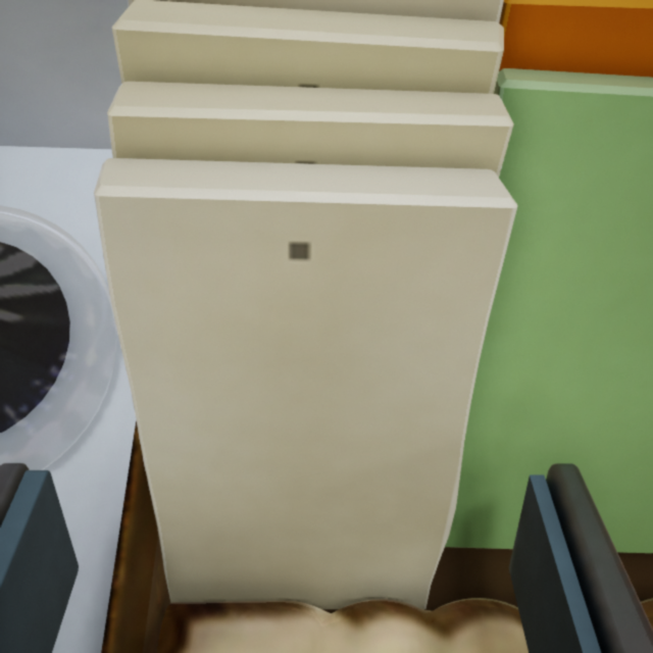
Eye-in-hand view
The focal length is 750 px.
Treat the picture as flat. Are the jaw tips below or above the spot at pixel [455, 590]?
Above.

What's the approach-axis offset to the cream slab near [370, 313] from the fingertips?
1.0 cm.

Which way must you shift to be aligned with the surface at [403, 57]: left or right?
Right.

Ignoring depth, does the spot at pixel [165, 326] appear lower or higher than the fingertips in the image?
Higher.

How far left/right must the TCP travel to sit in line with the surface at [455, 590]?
Right 3.1 cm.

